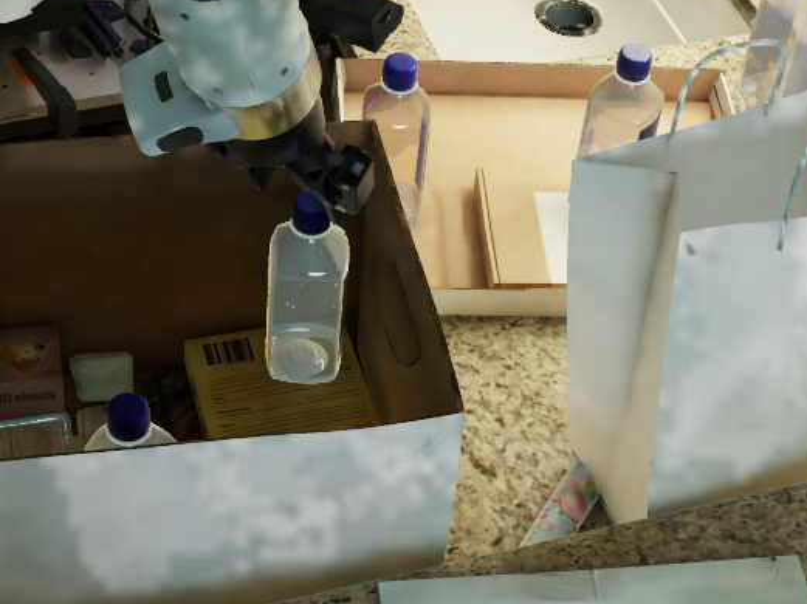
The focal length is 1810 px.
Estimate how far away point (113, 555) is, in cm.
124.0
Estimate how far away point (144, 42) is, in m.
1.725
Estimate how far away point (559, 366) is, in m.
1.620
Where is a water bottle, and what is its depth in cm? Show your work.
Position in the image: (302, 327)
Endpoints: (268, 300), (345, 304)
Span in the image = √((345 - 268)² + (304 - 300)²) = 77 px
Actual span ≈ 6.1 cm
Depth = focal length · actual span / span in the image = 1810 · 6.1 / 77 = 143.4 cm
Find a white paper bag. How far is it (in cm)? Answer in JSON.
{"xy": [700, 336], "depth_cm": 126.9}
